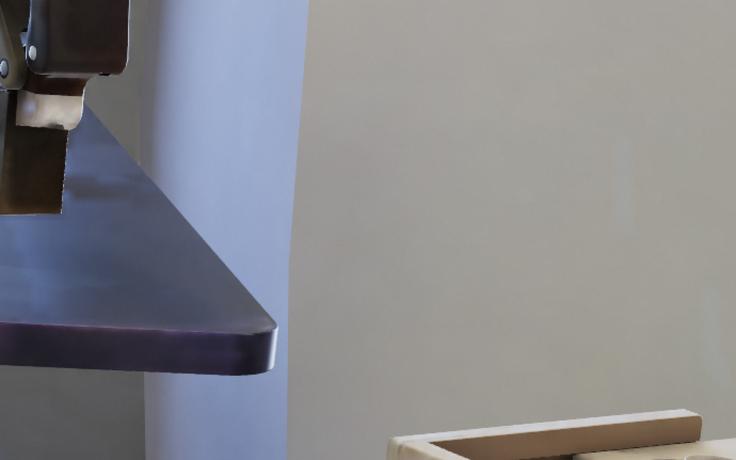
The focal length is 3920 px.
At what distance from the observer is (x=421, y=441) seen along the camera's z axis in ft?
4.290

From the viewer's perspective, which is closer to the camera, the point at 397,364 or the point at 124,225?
the point at 124,225

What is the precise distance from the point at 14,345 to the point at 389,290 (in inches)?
43.55

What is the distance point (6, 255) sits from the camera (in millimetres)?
1487

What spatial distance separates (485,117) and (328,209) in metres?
0.115

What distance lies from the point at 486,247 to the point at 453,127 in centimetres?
8.2

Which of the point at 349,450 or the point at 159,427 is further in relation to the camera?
the point at 159,427

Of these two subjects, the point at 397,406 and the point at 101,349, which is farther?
the point at 397,406

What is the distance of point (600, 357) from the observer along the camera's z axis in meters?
2.525

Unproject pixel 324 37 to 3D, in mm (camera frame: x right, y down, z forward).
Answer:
(-27, -119, 2429)

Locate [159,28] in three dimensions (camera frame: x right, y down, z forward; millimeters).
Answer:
(-154, -149, 2892)

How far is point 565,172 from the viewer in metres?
2.487

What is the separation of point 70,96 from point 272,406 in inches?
55.23

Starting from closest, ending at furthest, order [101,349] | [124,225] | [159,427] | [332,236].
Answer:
[101,349]
[124,225]
[332,236]
[159,427]

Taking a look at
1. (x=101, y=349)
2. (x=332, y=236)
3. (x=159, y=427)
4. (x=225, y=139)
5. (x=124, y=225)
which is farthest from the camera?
(x=159, y=427)

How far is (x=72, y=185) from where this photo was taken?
1633 mm

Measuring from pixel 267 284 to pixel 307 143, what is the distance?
125mm

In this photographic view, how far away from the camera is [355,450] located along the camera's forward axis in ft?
8.221

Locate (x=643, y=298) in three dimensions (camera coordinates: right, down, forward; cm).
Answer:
(17.7, 4.4, 252.0)

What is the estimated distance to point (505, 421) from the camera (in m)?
2.523

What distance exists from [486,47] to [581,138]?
0.088m

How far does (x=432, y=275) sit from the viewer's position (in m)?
2.482

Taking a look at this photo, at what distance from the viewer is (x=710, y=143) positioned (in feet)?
8.220
